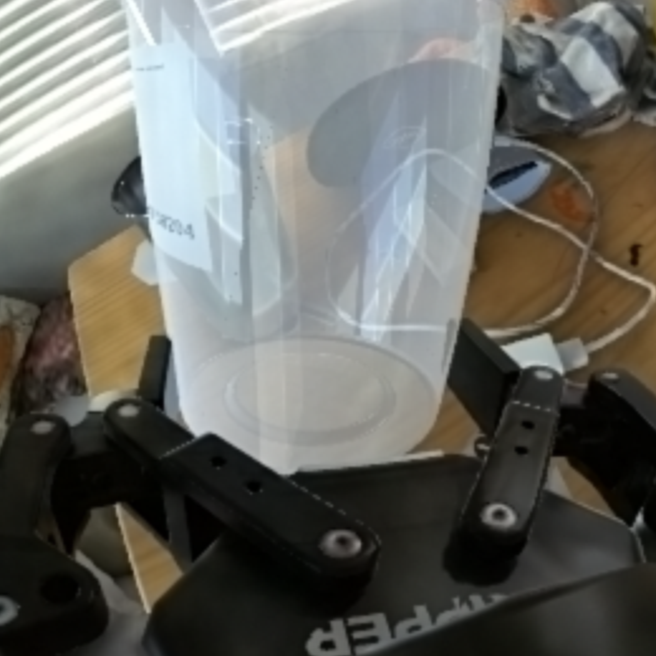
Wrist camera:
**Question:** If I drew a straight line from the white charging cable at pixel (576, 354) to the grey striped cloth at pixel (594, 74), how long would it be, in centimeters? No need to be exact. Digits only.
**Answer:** 22

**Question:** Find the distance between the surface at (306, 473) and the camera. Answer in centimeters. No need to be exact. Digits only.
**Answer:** 10

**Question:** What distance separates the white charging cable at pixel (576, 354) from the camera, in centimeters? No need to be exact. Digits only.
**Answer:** 25

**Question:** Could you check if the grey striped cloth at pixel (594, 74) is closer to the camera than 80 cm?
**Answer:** Yes

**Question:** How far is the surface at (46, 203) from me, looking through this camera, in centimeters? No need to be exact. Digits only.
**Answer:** 115

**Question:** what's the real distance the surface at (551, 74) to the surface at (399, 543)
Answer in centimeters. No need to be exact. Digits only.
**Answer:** 38

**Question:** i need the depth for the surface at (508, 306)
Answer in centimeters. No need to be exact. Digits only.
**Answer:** 31

